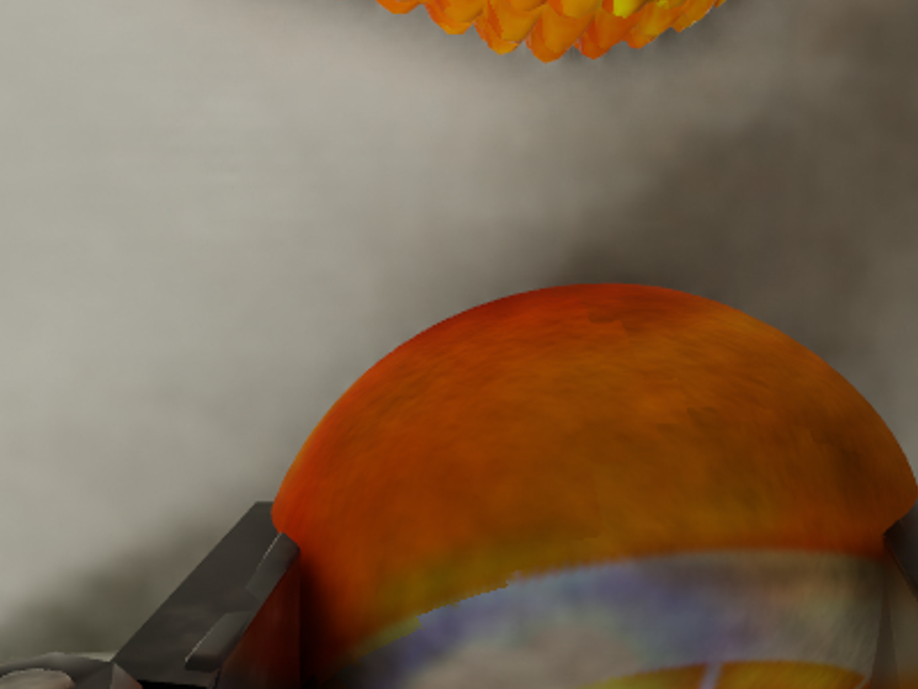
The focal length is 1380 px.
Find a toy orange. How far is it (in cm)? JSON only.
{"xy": [532, 543], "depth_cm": 9.4}
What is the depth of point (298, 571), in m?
0.103
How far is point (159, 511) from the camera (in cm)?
16.1
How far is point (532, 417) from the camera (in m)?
0.098
